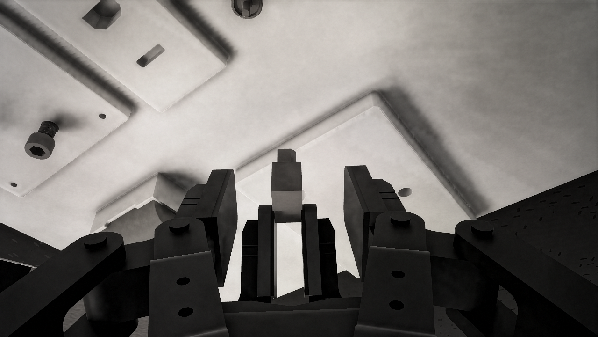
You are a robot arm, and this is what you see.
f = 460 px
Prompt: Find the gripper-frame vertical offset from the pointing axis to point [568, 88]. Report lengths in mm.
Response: up 13mm

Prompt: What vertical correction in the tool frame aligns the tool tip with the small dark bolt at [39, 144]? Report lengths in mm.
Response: down 10mm

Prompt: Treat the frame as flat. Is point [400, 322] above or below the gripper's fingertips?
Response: below

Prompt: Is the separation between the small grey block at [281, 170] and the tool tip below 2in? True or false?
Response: true

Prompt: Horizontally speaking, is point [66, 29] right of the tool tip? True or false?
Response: false

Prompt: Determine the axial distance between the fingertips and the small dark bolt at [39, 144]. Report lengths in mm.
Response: 91mm

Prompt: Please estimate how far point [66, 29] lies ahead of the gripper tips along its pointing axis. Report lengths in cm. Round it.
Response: 9cm

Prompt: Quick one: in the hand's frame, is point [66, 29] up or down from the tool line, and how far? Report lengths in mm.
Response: up 47mm

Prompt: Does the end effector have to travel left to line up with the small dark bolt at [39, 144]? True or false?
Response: true

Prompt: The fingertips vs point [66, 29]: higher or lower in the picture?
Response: lower

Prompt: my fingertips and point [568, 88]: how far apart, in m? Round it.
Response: 0.19m

